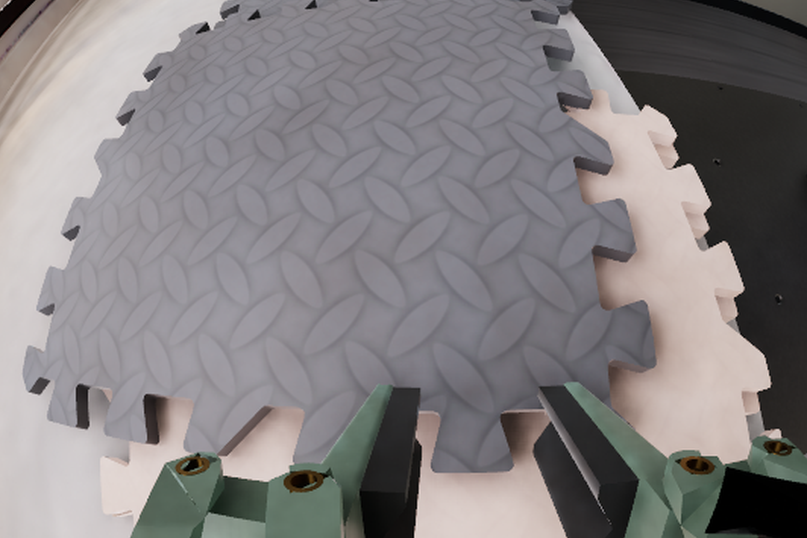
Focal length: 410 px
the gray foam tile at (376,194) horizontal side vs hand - Left.
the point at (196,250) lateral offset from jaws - Left 12cm.
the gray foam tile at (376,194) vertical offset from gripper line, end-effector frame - Up 7cm.
